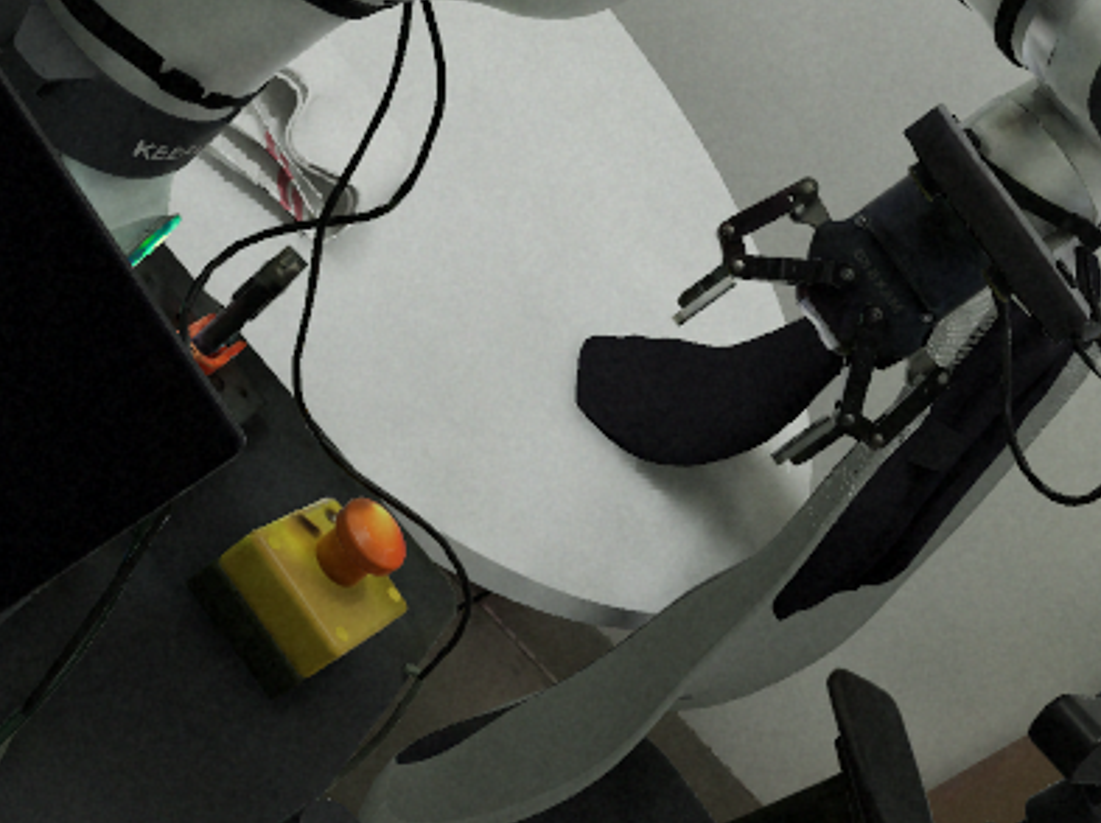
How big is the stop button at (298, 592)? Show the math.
True span ≈ 9.9 cm
Edges: (227, 640), (398, 526)
Apparent span = √((398 - 227)² + (640 - 526)²) = 206 px
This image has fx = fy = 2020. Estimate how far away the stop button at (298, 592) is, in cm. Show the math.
Distance from the camera = focal length · true span / apparent span = 2020 · 9.9 / 206 = 97.1 cm
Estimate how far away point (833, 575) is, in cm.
145.8
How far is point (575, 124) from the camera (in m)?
1.79
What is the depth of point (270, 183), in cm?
132.1
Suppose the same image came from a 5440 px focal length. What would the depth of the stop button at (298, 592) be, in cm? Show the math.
Distance from the camera = focal length · true span / apparent span = 5440 · 9.9 / 206 = 261.4 cm
